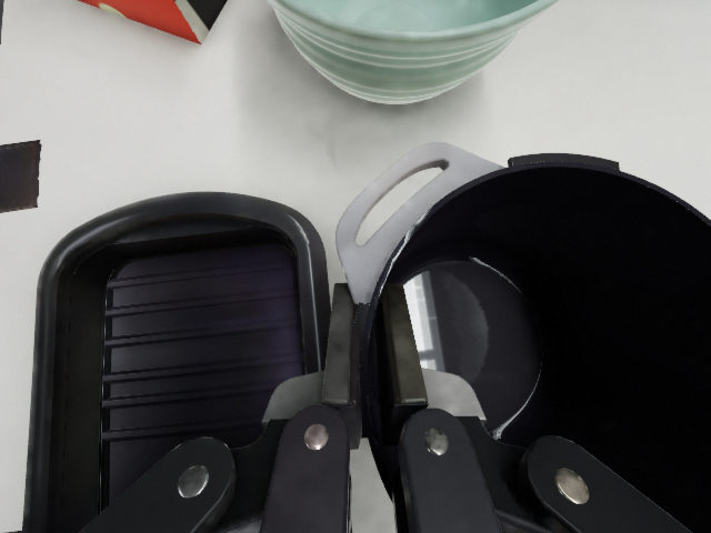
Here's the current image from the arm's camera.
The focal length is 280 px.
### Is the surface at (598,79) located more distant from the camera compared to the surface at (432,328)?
Yes.

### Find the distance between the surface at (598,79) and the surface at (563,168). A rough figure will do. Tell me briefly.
The surface at (563,168) lies at a distance from the surface at (598,79) of about 7 in.

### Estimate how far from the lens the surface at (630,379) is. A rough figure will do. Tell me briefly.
The surface at (630,379) appears at a camera distance of 4 in.

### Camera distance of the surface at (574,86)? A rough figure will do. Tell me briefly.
The surface at (574,86) has a depth from the camera of 8 in.

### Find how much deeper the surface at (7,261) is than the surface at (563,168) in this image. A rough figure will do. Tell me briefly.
Measured from the camera, the surface at (7,261) sits behind the surface at (563,168) by 4 in.

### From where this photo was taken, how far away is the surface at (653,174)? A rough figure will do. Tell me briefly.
The estimated depth of the surface at (653,174) from the camera is 7 in.

